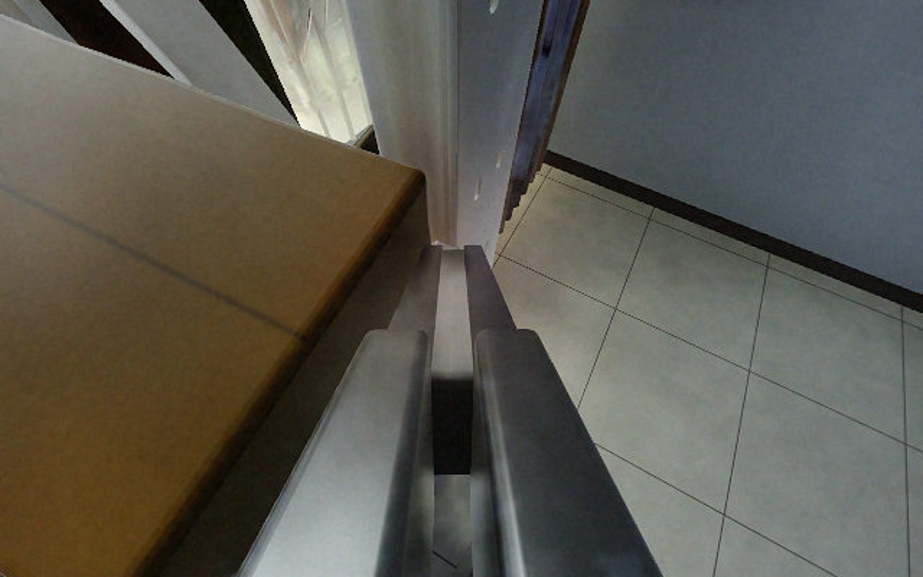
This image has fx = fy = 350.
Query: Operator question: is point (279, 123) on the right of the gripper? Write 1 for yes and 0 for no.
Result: 0
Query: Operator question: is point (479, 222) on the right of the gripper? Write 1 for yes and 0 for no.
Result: 1
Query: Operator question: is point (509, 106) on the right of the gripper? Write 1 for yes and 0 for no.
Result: 1
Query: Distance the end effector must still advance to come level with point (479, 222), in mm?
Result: 66
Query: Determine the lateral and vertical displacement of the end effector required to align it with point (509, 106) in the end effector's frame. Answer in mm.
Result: 19 to the right, then 42 up
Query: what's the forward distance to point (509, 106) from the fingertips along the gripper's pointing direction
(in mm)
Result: 48
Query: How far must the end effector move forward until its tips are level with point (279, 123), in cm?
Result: 0.9
